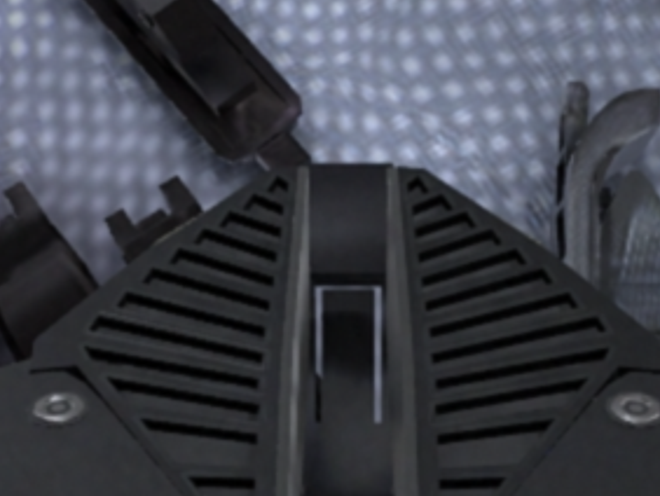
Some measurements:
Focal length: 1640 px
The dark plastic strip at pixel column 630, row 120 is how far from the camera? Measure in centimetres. 25.8 cm
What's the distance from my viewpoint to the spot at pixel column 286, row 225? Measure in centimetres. 18.2 cm
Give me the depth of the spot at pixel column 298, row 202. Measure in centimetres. 18.7 cm
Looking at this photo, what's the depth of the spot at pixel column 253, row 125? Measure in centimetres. 27.1 cm
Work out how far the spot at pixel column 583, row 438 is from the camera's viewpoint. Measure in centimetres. 14.9 cm
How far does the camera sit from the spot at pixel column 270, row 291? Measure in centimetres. 17.3 cm
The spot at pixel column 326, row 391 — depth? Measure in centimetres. 20.0 cm
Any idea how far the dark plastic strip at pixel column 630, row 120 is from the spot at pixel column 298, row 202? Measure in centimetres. 8.9 cm
